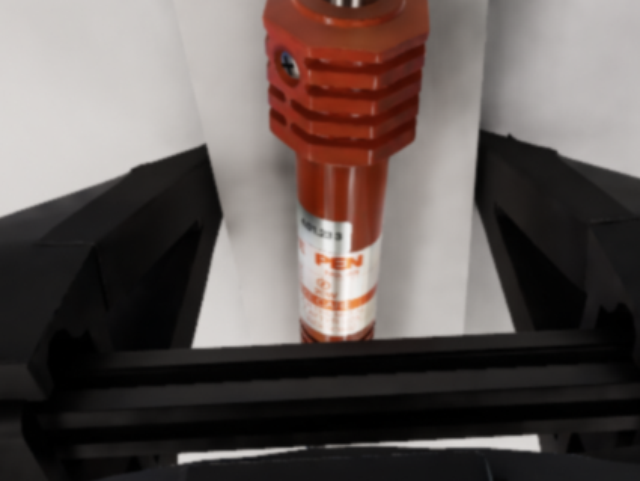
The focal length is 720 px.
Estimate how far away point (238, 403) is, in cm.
8.9
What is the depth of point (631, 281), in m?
0.091
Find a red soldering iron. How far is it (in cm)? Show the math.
Position in the image: (363, 79)
Opposite edges: (263, 14), (427, 3)
Apparent size = √((427 − 263)² + (14 − 3)²) = 164 px
Actual size ≈ 2.5 cm
Distance from the camera = focal length × actual size ÷ apparent size = 720 × 2.5 ÷ 164 = 11.0 cm
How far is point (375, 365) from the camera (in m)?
0.096
